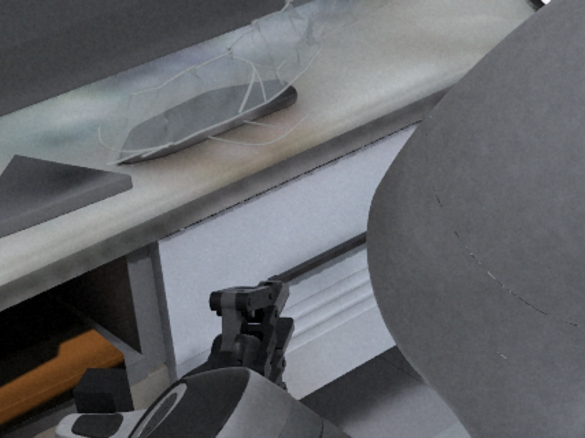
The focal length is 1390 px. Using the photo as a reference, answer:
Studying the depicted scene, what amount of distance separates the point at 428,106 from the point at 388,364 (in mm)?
428

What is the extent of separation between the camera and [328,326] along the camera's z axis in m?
1.072

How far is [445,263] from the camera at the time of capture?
487 millimetres

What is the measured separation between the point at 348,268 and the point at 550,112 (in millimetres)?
624

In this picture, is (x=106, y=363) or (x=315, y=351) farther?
(x=315, y=351)

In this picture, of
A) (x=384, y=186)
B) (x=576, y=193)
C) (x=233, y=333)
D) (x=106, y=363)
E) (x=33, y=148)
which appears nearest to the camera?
(x=576, y=193)

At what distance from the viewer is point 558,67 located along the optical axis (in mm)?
444

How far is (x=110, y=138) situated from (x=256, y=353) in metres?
0.216

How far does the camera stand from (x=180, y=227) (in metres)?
0.931

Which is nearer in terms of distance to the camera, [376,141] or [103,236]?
[103,236]

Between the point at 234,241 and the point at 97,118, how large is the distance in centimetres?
15.2

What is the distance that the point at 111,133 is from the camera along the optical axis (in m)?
1.015

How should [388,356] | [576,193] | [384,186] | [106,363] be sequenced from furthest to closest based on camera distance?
[388,356]
[106,363]
[384,186]
[576,193]

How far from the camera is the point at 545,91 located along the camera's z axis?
0.447 meters

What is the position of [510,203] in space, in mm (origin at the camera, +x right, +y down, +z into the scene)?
(72, -5, 460)

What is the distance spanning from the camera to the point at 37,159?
95.9 centimetres

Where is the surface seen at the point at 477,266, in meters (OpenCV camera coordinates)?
(0.064, 0.016, 0.478)

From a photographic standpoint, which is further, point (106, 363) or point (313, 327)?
point (313, 327)

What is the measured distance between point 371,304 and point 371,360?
32.8cm

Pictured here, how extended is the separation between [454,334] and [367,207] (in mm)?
553

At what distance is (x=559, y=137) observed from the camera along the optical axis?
0.443 metres

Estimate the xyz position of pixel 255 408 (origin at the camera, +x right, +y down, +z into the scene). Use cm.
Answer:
(-1.8, 9.1, 66.6)

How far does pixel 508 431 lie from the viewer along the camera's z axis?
543 millimetres
